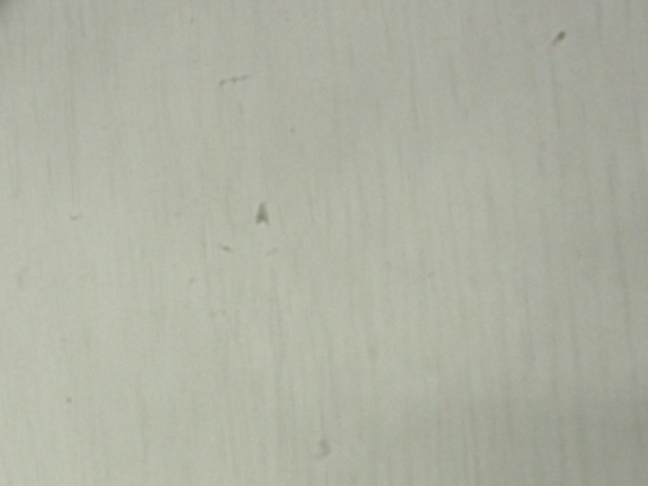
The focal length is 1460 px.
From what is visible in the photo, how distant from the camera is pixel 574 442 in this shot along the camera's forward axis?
0.331 meters

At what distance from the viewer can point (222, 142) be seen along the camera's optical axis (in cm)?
37.9

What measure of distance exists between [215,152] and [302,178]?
2.7 cm

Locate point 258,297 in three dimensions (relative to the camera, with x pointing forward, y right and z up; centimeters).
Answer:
(37.0, -1.7, -1.4)

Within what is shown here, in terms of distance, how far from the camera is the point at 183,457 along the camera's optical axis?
377mm

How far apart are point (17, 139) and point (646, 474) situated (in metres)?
0.196

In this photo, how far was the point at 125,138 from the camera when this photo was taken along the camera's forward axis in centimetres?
39.2

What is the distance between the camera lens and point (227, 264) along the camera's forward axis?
375mm

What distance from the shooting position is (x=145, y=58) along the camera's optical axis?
0.391m

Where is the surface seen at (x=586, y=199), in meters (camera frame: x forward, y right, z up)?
(0.334, 0.059, 0.010)

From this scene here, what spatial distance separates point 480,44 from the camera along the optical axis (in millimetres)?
348

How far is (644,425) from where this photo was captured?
32.4 cm

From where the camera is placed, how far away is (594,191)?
333mm

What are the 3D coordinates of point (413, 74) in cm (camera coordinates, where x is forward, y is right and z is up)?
(35.6, 2.1, 4.1)
